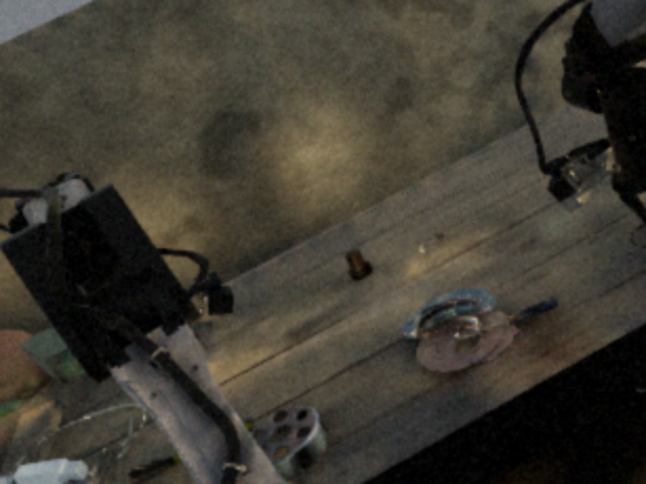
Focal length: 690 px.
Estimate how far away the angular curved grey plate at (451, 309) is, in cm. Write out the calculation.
True span ≈ 12.2 cm
Edges: (402, 328), (492, 294)
Apparent span = √((492 - 402)² + (328 - 294)²) = 96 px
Distance = focal length · true span / apparent span = 690 · 12.2 / 96 = 87.7 cm
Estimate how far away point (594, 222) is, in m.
0.973
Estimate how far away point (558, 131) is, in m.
1.306
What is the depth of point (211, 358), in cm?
109.0
